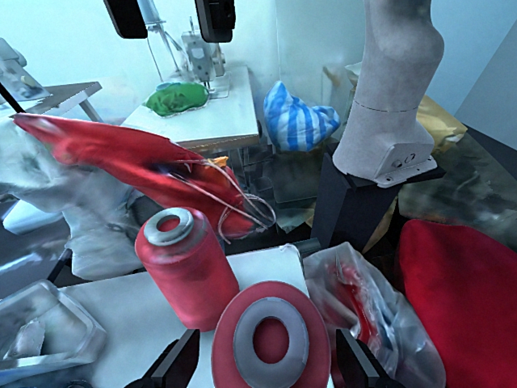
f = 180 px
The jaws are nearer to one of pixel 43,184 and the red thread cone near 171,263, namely the red thread cone near 171,263.
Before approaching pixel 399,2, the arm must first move 175 millimetres to the right and 369 millimetres up.
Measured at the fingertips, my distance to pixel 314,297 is 293 millimetres.
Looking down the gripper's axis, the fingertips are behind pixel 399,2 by 87 millimetres.
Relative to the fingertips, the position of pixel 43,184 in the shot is higher.
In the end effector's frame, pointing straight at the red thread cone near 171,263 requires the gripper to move up.
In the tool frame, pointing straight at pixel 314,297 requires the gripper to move down.
